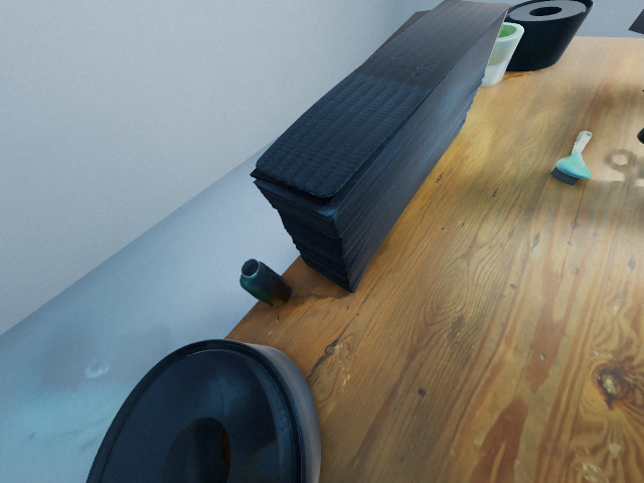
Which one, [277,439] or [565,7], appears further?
[565,7]

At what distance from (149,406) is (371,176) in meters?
0.30

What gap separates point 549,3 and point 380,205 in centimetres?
76.1

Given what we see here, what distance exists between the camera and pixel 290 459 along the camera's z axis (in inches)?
6.13

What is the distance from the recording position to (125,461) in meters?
0.17

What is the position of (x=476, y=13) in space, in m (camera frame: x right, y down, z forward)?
(0.212, -0.313, 0.276)

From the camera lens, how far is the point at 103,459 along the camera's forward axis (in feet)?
0.59

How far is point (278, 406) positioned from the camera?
0.571ft

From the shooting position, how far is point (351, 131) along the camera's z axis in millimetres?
182

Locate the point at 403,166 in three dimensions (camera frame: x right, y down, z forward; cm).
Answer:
(9.8, -9.1, 24.4)

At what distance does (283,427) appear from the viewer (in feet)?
0.55

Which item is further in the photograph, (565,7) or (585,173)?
(565,7)

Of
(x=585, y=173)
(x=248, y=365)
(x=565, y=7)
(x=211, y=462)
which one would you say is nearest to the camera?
(x=248, y=365)

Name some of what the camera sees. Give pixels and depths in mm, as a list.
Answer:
- dark rectangular block (272, 180): 178 mm
- small dark tapered cylinder (265, 286): 256 mm
- dark strip (327, 134): 185 mm
- utensil (571, 166): 317 mm

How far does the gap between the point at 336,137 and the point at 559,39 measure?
0.70 meters

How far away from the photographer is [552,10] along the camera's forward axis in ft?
1.57

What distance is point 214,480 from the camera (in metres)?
0.20

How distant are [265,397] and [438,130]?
39.9 cm
